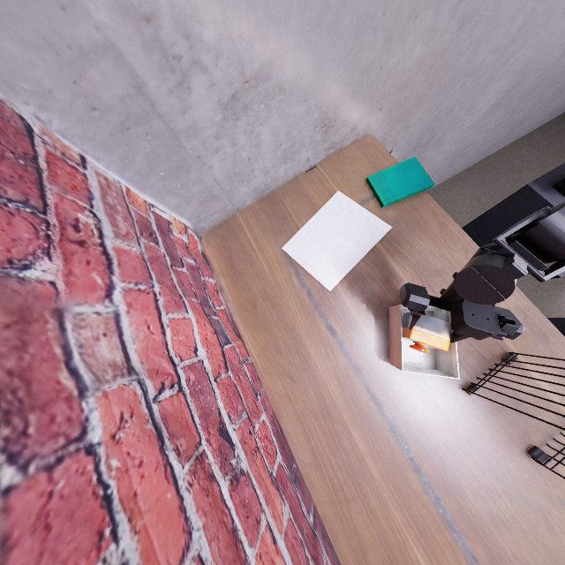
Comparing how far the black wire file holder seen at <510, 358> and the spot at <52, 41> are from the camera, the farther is the black wire file holder seen at <510, 358>.
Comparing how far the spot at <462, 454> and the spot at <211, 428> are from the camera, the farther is the spot at <462, 454>.
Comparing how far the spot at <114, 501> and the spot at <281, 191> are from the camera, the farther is the spot at <281, 191>.
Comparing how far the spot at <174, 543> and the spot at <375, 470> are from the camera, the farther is the spot at <375, 470>.
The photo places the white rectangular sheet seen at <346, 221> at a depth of sixty-one centimetres.
